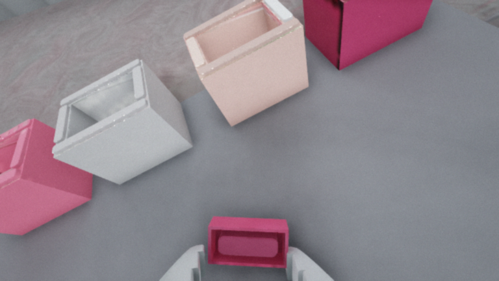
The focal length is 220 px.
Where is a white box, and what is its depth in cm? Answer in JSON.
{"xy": [100, 142], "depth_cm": 12.6}
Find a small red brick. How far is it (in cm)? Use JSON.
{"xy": [249, 234], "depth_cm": 9.0}
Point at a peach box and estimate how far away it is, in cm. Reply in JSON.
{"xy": [266, 70], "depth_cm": 13.0}
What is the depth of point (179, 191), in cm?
14.4
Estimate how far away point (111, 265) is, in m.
0.133
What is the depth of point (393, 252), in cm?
9.7
